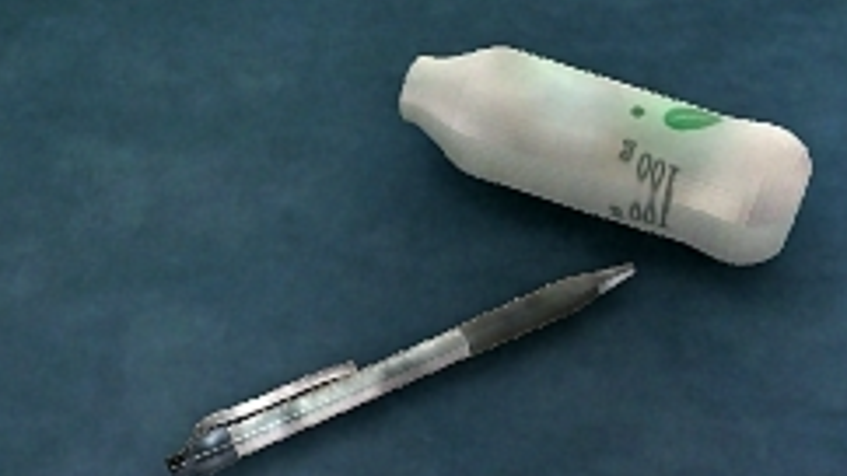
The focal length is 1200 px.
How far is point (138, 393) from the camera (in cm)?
34.1
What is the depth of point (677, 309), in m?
0.342
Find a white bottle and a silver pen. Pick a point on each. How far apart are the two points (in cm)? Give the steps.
White bottle: at (642, 159), depth ≈ 33.1 cm
Silver pen: at (491, 334), depth ≈ 33.3 cm
Difference in the image plane ≈ 6.4 cm
Depth difference = 33.3 - 33.1 = 0.2 cm
Total distance = √(difference in the image plane² + depth difference²) = √(6.4² + 0.2²) = 6.4 cm
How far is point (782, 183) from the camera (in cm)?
31.9
